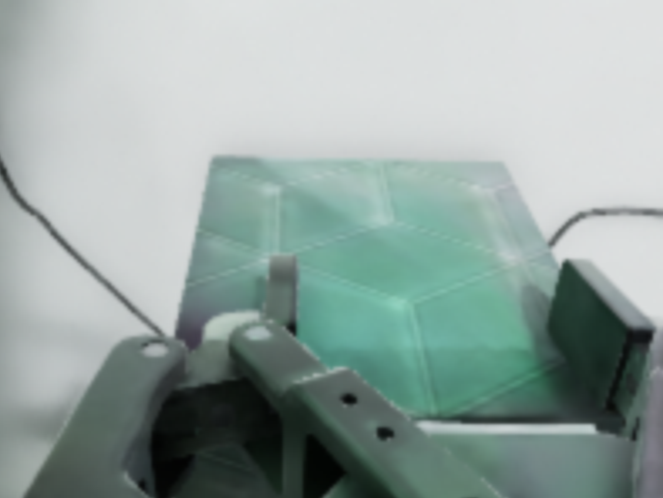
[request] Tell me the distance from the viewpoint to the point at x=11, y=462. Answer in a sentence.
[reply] It's about 333 mm away.
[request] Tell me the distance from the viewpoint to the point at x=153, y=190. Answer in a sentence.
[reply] It's about 260 mm away.
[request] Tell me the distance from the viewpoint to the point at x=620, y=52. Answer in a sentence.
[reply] It's about 244 mm away.
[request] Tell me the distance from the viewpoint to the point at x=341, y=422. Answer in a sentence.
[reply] It's about 87 mm away.
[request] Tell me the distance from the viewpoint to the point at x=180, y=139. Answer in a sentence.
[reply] It's about 250 mm away.
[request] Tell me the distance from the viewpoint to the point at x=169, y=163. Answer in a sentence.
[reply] It's about 255 mm away.
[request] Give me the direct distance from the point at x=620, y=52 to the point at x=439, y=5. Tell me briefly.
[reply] Approximately 69 mm.
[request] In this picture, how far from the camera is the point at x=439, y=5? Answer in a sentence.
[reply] The camera is 233 mm from the point at x=439, y=5.
